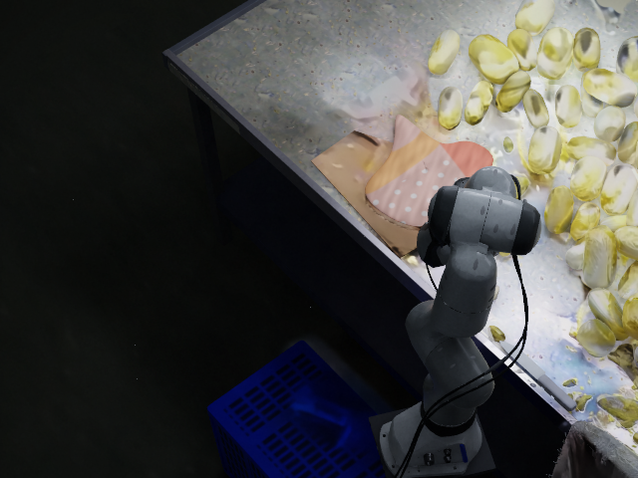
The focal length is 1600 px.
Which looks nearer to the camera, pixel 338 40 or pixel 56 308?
pixel 338 40

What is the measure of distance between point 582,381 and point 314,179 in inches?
34.41

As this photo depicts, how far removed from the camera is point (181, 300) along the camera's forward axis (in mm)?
4826

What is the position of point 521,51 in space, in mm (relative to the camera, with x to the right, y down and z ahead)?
(528, -489, 4160)

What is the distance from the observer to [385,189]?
3952 mm

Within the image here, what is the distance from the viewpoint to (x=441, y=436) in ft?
11.168

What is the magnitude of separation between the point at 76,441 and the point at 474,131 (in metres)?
1.454

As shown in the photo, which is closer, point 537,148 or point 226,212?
point 537,148

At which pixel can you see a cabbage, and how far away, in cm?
[605,274], 370.1 cm

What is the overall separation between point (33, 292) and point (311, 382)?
1102 mm

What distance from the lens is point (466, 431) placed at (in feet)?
11.195

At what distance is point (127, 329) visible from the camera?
15.664 ft

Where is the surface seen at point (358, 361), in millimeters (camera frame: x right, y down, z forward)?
(114, 358, 4646)

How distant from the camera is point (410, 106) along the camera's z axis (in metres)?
4.154

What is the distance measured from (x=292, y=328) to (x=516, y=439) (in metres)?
0.854

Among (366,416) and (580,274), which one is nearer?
(580,274)

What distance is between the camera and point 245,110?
418.5 centimetres

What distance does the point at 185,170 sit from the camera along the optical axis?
5.141m
